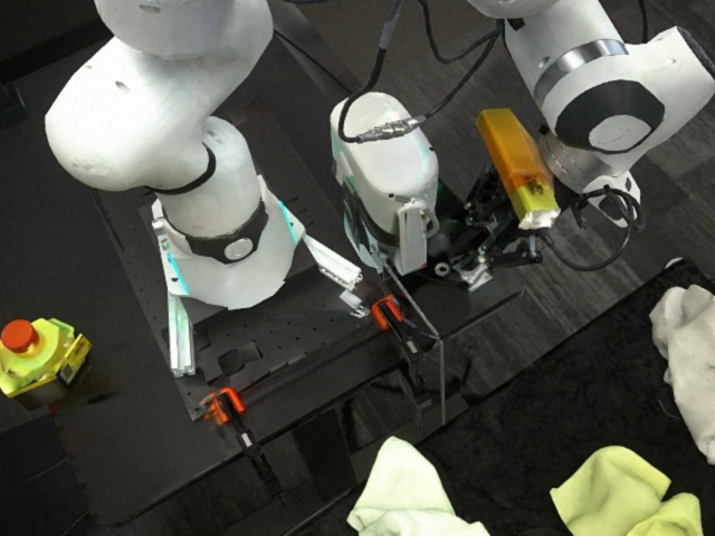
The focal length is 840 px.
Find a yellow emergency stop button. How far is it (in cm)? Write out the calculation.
Position in the image: (49, 375)
Edges: (12, 397), (64, 324)
Size in pixels = sqrt((64 - 12)^2 + (397 - 324)^2) = 90 px
Physical size: about 10.6 cm
Depth = focal length * physical size / size in pixels = 840 * 10.6 / 90 = 98.9 cm
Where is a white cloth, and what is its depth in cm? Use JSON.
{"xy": [694, 319], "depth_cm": 91.2}
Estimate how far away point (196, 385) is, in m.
1.04
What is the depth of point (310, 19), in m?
2.62
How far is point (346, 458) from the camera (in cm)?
156.7
